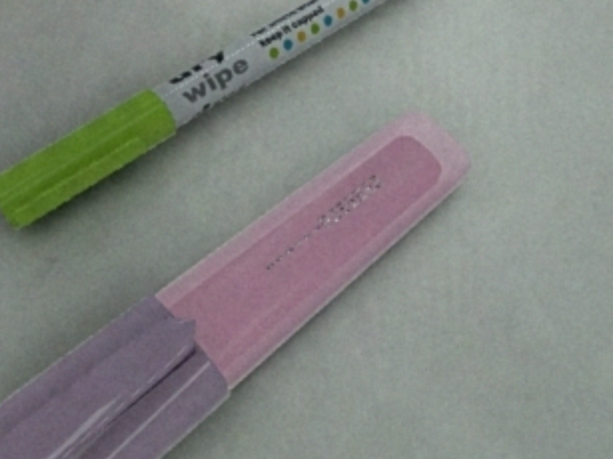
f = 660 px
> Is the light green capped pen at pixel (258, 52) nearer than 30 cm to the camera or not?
yes
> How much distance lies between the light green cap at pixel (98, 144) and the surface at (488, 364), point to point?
9.9 cm
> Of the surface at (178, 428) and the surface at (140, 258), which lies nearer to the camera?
the surface at (178, 428)
